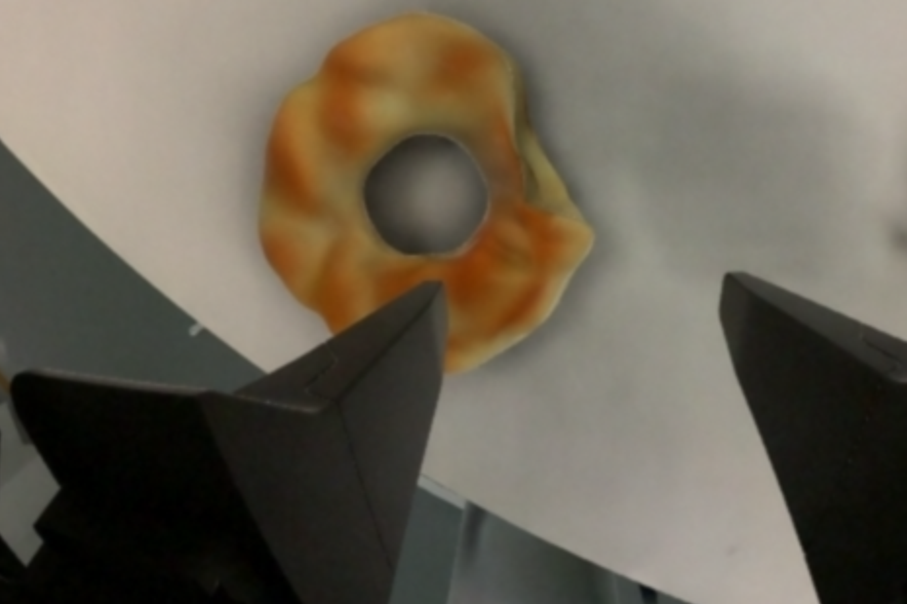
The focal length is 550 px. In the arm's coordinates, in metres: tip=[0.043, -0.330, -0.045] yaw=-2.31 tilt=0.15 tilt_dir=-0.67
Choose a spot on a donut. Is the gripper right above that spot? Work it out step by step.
Donut: at (396, 55)
Spot straight below the gripper: (574, 251)
Offset right in the picture ≈ -0.044 m
Offset up in the picture ≈ 0.054 m
Picture right, in the arm's axes = (cos(yaw), sin(yaw)) = (cos(-2.31), sin(-2.31)) = (-0.674, -0.739)
Picture up, in the arm's axes = (-sin(yaw), cos(yaw)) = (0.739, -0.674)
Move = offset right * picture right + offset up * picture up = -0.044 * (-0.674, -0.739) + 0.054 * (0.739, -0.674) = (0.070, -0.004) m
Goal = tip + move = (0.043, -0.330) + (0.070, -0.004) = (0.113, -0.334) m
Distance to move = sqrt(0.070^2 + (-0.004)^2) = 0.070 m
Lined up (within 0.02 m)? 0.070 >= 0.02, so no
